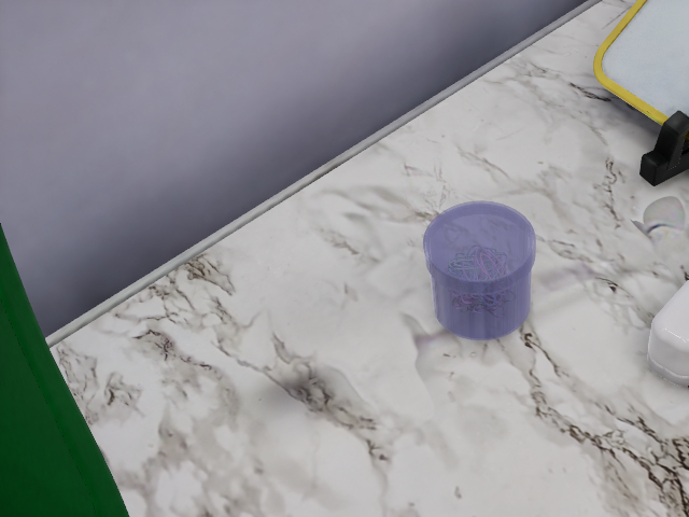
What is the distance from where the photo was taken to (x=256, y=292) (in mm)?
581

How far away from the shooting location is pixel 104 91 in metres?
0.563

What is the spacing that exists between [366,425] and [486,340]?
0.080 metres

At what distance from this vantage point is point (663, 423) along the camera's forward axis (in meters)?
0.492

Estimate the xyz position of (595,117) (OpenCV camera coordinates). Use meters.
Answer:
(0.158, -0.088, 0.641)

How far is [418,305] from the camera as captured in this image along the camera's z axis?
56.0 centimetres

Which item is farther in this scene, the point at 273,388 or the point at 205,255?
the point at 205,255

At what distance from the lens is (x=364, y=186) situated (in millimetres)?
626

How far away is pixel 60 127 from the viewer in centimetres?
55.9

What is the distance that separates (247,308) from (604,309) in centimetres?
19.5

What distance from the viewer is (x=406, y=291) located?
0.567 metres

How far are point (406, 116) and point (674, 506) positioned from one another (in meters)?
0.324

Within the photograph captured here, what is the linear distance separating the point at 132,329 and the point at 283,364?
0.305ft

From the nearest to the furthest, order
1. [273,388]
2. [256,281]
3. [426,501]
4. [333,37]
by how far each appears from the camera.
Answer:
[426,501], [273,388], [256,281], [333,37]

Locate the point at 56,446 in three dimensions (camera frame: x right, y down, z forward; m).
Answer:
(-0.056, 0.036, 0.198)

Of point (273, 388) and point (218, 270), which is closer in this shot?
point (273, 388)

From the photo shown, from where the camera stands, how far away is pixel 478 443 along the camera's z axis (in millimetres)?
498

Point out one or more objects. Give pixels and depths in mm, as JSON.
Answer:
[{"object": "small purple round container", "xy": [472, 308], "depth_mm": 517}]
